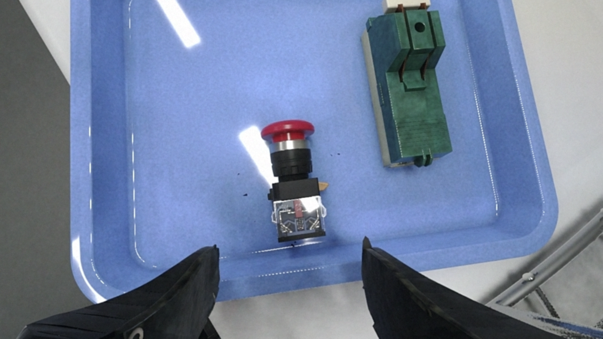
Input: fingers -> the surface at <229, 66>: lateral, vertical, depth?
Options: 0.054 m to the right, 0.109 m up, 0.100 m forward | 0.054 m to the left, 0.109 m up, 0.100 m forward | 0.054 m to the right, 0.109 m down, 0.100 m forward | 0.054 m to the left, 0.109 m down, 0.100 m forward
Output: 0.054 m to the left, 0.109 m up, 0.100 m forward
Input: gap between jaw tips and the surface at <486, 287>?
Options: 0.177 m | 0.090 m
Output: 0.177 m
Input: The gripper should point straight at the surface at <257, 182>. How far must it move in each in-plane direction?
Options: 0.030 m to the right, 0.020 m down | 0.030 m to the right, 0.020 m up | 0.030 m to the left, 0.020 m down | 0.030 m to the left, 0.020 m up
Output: 0.030 m to the left, 0.020 m up
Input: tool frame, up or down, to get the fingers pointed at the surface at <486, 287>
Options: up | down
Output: down
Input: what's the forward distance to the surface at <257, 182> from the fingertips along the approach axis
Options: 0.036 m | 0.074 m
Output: 0.074 m
